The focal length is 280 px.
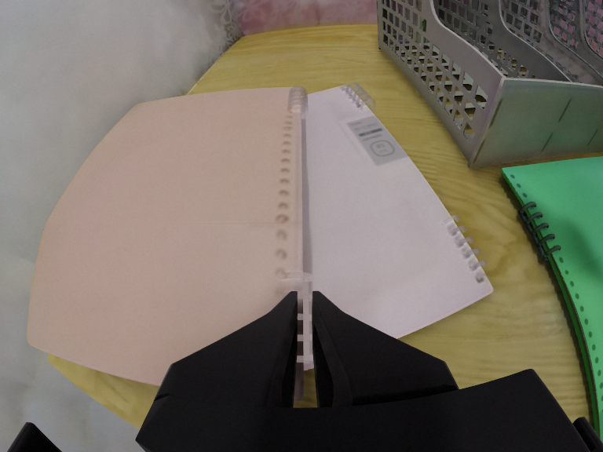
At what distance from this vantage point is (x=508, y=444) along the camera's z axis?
23mm

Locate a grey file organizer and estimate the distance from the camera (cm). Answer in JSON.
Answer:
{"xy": [525, 117], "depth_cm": 14.7}

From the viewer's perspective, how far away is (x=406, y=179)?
20.1cm

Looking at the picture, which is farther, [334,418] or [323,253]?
[323,253]

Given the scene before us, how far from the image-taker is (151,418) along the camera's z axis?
0.099 ft

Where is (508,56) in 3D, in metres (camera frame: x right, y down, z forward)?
(0.199, -0.164, 0.180)

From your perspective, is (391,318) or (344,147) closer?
(391,318)

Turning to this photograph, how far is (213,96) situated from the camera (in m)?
0.241

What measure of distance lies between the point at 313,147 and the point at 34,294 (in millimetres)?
249

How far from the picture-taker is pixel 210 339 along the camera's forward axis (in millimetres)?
118

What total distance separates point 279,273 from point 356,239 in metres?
0.072

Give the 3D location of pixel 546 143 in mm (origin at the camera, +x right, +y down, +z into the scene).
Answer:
(217, -73, 171)

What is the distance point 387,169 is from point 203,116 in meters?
0.157

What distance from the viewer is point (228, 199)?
5.86 inches

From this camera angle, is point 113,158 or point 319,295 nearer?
point 319,295

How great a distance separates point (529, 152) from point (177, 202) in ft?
0.915

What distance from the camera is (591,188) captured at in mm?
154

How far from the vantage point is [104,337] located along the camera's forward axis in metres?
0.115
